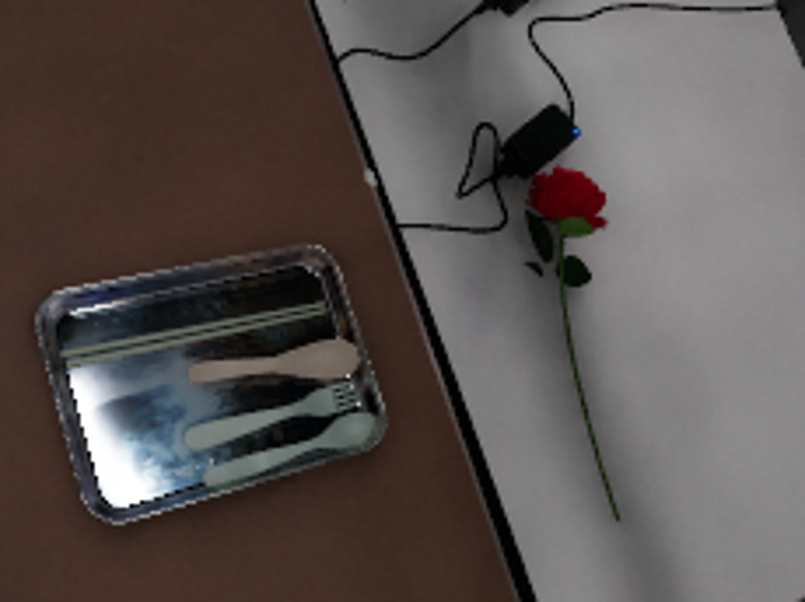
Input: What's the 3D distance the pale green spoon at [229, 470] to the power brick at [523, 148]? Measure in inches.
Output: 17 inches
Input: What's the actual width across the silver metal tray? Measure in inches.
Output: 10 inches
Input: Checking: how far is the pink beige spoon at [344, 362] from the pale green fork at [211, 435]? Measure in inches.
Output: 5 inches
Input: how far away is the pale green fork from the camera in this shot
Measure in inches.
Output: 31 inches
